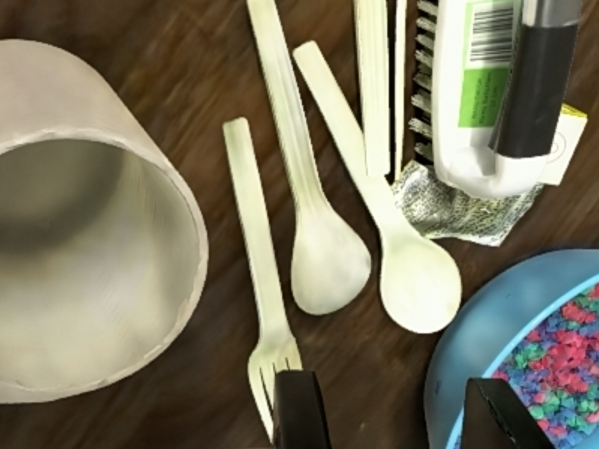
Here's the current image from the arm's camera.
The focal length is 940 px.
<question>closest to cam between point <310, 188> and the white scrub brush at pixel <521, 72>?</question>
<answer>The white scrub brush at pixel <521, 72></answer>
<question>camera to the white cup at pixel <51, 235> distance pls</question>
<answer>33.4 centimetres</answer>
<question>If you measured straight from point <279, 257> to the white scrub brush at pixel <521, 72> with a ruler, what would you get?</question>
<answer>12.6 centimetres</answer>
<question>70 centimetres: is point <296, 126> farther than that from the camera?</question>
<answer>No</answer>
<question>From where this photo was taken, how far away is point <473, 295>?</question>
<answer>43.6 centimetres</answer>
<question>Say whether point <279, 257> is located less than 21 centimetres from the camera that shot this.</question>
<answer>No</answer>
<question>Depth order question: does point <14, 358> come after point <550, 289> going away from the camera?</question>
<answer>No</answer>
